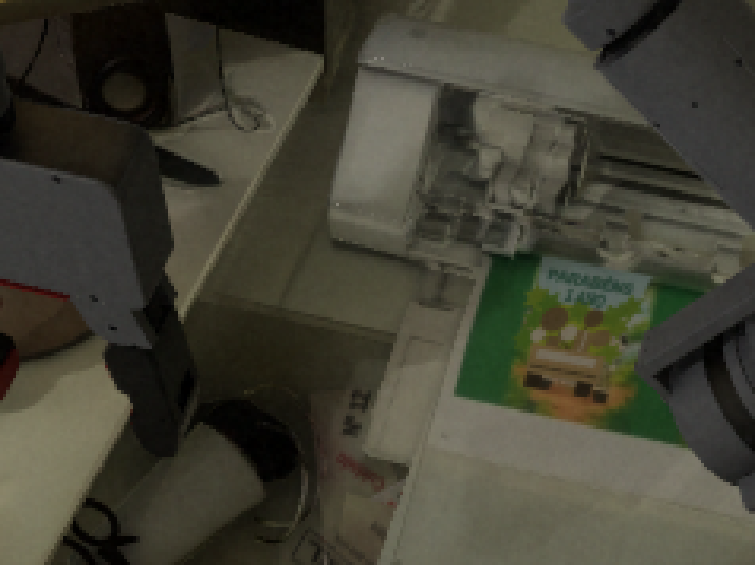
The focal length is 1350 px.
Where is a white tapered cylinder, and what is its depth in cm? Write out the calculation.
Location: (185, 499)
Edges: (120, 554), (240, 454)
Apparent size = √((240 - 120)² + (554 - 454)²) = 156 px
Real size ≈ 12.6 cm
Distance = focal length · real size / apparent size = 1350 · 12.6 / 156 = 109.0 cm
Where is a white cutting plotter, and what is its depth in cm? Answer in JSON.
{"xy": [550, 122], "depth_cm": 109.0}
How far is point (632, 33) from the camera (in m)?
0.63
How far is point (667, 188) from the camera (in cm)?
112.8
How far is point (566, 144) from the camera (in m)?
1.09
